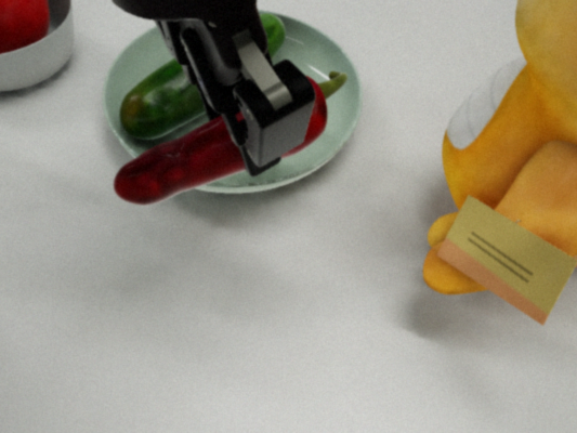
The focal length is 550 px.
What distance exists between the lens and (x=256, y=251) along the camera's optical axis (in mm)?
368

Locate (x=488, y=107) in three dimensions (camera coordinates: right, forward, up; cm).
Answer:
(11.3, 31.1, 6.2)

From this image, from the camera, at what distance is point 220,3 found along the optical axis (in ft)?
0.665

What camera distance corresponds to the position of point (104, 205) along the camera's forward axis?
384 millimetres

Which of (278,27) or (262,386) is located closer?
(262,386)

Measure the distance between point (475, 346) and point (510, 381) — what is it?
2.7 centimetres

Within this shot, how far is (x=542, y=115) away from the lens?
27.2 cm

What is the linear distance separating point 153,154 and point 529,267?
20.5 centimetres

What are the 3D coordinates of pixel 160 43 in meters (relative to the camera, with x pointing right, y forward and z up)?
(-0.109, 0.463, 0.147)

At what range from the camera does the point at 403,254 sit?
0.372 meters

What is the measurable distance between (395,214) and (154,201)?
17.4cm

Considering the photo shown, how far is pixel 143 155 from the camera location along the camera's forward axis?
12.12 inches

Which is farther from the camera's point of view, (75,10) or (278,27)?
(75,10)

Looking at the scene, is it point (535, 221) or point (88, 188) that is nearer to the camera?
point (535, 221)

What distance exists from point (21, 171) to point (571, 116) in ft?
1.172

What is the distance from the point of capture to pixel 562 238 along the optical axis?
265mm

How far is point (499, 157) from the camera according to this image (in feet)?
0.994
